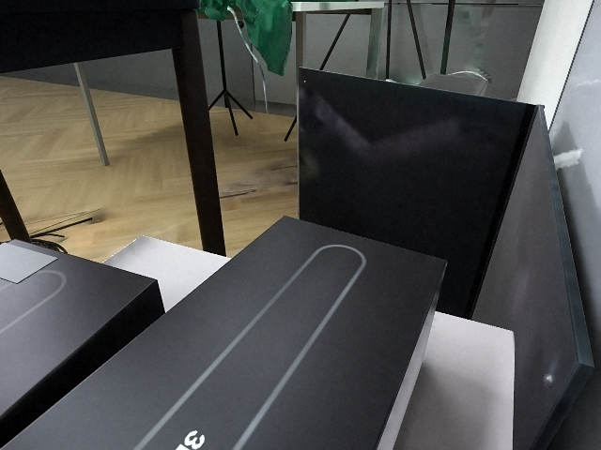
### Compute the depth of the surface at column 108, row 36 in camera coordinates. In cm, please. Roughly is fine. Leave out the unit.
39

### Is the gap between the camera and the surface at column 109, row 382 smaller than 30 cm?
yes

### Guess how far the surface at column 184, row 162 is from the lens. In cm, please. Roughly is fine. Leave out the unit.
199

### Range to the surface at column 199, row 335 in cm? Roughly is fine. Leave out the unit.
15

